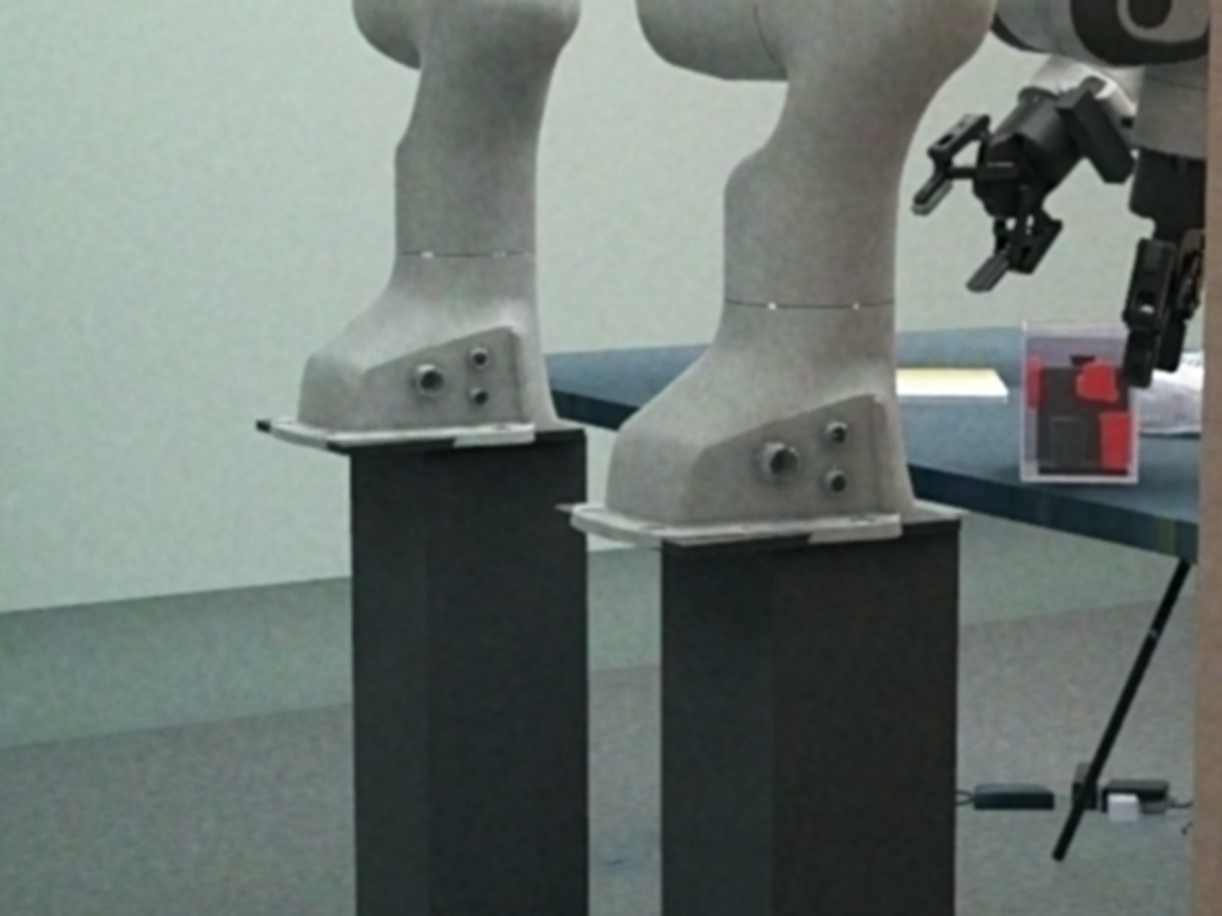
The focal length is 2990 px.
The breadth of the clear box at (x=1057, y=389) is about 0.08 m.
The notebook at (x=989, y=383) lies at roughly 2.58 m from the camera.
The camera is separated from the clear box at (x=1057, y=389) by 2.07 m.
